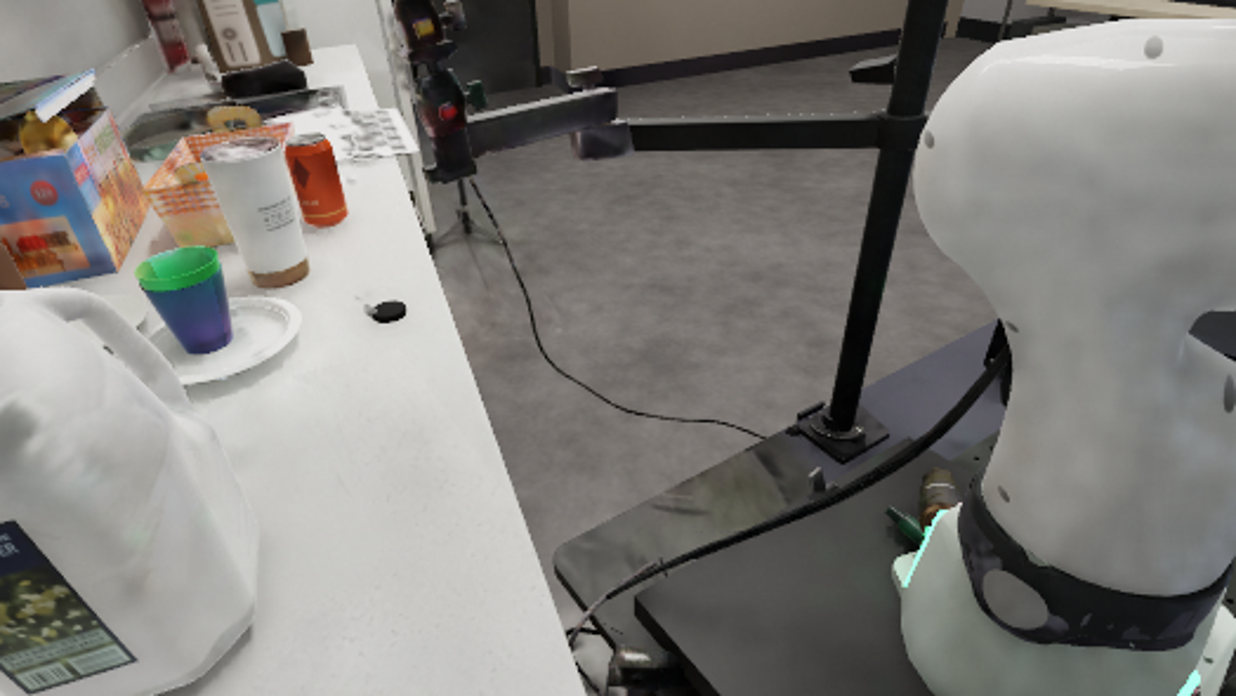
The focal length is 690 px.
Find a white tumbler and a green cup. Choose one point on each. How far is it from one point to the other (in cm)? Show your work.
White tumbler: pixel (232, 166), depth ≈ 75.1 cm
Green cup: pixel (192, 265), depth ≈ 73.1 cm
Gap in the image plane ≈ 11.7 cm
Depth gap = 75.1 − 73.1 = 2.0 cm
Straight-line distance = √(gap in the image plane² + depth gap²) = √(11.7² + 2.0²) = 11.9 cm
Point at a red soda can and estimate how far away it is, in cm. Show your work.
Location: (329, 194)
Edges: (304, 134), (327, 227)
Apparent size = √((327 − 304)² + (227 − 134)²) = 96 px
Physical size ≈ 12.8 cm
Depth = focal length × physical size ÷ apparent size = 690 × 12.8 ÷ 96 = 92.0 cm
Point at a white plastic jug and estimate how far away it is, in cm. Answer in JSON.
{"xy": [142, 553], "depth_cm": 35.2}
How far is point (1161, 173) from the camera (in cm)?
24.8
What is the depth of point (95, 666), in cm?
37.0
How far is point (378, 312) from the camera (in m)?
0.759
